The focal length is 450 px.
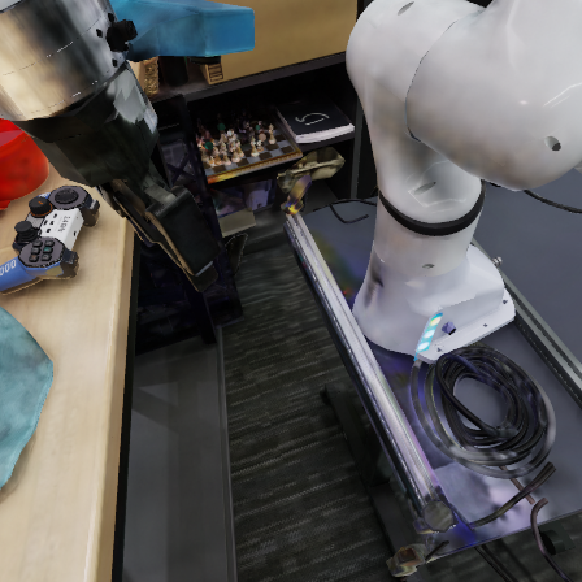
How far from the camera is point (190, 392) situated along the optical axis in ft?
4.866

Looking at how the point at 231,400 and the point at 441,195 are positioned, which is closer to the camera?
the point at 441,195

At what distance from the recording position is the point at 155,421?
1.416 m

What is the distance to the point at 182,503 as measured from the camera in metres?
1.244

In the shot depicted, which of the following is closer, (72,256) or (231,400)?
(72,256)

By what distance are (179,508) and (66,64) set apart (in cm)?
127.4

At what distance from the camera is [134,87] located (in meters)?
0.268

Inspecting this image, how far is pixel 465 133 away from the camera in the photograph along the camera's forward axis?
35.9 cm

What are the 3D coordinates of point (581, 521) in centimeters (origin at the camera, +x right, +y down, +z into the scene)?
(75.8, 60.7, 120.2)

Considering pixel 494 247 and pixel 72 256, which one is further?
pixel 494 247

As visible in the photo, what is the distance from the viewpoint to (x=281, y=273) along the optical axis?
1841mm

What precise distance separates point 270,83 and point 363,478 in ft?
4.901

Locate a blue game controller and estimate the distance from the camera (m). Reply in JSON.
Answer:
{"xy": [43, 248], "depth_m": 0.460}

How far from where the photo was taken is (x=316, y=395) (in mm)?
1465

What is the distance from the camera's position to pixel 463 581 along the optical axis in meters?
1.113

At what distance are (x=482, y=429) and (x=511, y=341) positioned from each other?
0.572 feet

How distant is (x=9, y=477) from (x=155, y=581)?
100.4 centimetres

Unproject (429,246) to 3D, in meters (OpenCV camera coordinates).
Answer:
(0.147, -0.047, 0.493)
